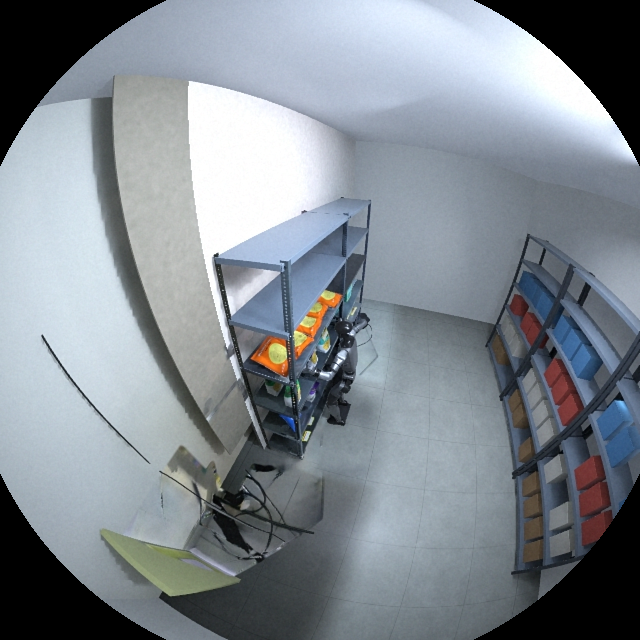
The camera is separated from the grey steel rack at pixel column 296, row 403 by 1.55 m.
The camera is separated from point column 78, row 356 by 0.64 m.
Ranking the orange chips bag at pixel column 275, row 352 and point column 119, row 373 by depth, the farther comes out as the orange chips bag at pixel column 275, row 352.
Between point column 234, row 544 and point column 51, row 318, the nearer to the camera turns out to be point column 51, row 318.
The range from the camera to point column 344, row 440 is 2.33 m.
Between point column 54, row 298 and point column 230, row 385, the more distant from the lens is point column 230, row 385.
